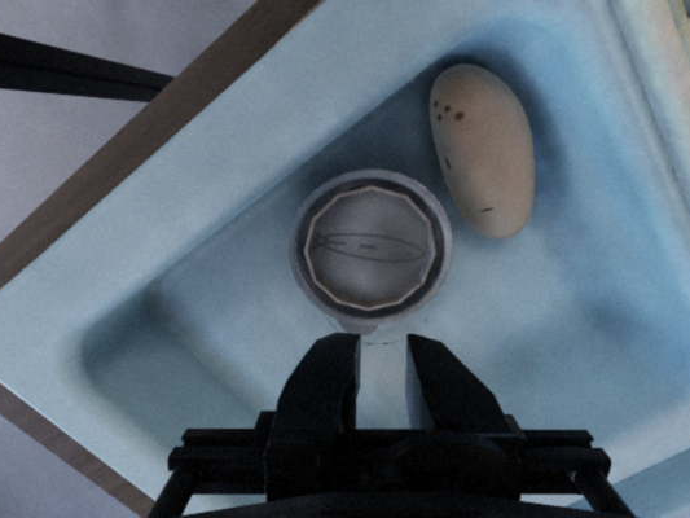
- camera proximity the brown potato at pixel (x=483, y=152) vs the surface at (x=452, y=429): The surface at (x=452, y=429)
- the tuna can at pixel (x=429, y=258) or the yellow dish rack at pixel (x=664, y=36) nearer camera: The yellow dish rack
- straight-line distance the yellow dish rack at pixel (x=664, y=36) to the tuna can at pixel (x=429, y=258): 3.7 inches
